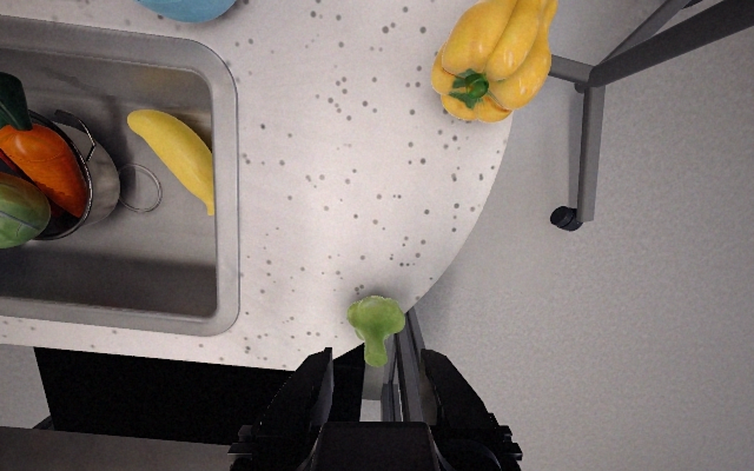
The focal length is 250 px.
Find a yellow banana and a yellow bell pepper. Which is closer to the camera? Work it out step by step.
Yellow banana: pixel (186, 160), depth ~ 18.8 cm
Yellow bell pepper: pixel (490, 42), depth ~ 9.8 cm
Compare the depths: 9.8 < 18.8
Closer to the camera: yellow bell pepper
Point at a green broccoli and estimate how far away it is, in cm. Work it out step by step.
Position in the image: (382, 313)
Edge pixels: (359, 337), (405, 317)
Size in the image = sqrt((405 - 359)**2 + (337 - 317)**2) = 50 px
Real size ~ 3.3 cm
Depth = focal length * real size / size in the image = 250 * 3.3 / 50 = 16.5 cm
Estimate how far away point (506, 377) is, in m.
0.849
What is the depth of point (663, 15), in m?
0.517
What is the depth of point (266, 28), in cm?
14.0
